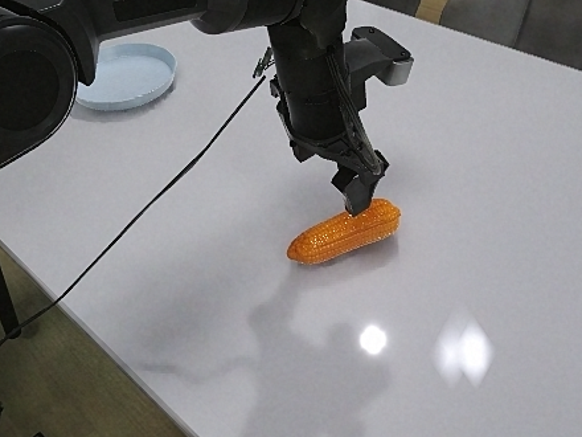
Tell me how far into the scene the orange corn seen at (371, 227) sits, measured from the camera. No need to be exact. 0.69 m or so.
For the log: distance between the orange corn seen at (371, 227) and the point at (553, 53)? No need to be exact. ~0.65 m
Can you tell if the point at (355, 80) is more than 0.2 m away from the camera? Yes
Is the point at (371, 223) farther from the camera than the point at (91, 24), or is it the other way around? The farther one is the point at (371, 223).
Between the point at (553, 53) and the point at (94, 3), which is at greater depth? The point at (553, 53) is farther.
Could you estimate how far the point at (373, 47) is from the camera? No need to be exact. Its depth is about 0.56 m.
